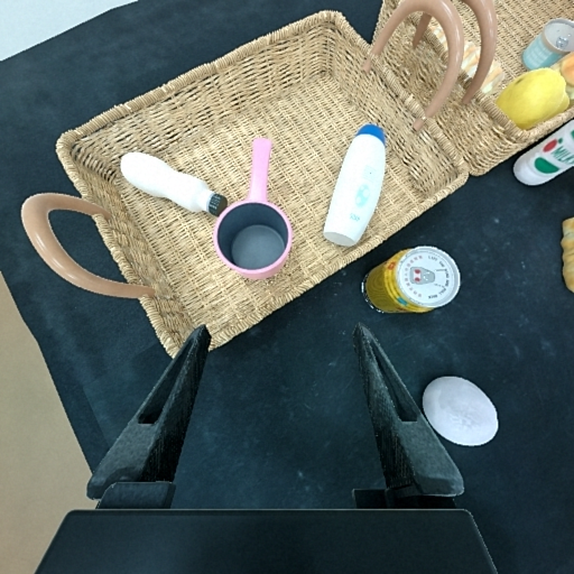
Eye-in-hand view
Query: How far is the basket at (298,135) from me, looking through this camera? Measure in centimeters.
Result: 30.3 centimeters.
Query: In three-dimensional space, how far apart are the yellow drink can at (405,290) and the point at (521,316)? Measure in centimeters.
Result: 22.2 centimeters.
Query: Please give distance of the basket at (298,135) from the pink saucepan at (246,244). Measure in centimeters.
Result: 18.6 centimeters.
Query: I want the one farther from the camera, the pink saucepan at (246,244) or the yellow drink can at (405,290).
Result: The pink saucepan.
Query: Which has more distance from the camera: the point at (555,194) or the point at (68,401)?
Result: The point at (555,194).
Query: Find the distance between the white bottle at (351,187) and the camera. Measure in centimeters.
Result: 24.5 centimeters.
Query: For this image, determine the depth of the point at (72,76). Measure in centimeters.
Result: 31.9 centimeters.
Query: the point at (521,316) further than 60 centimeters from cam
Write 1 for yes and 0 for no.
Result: 0
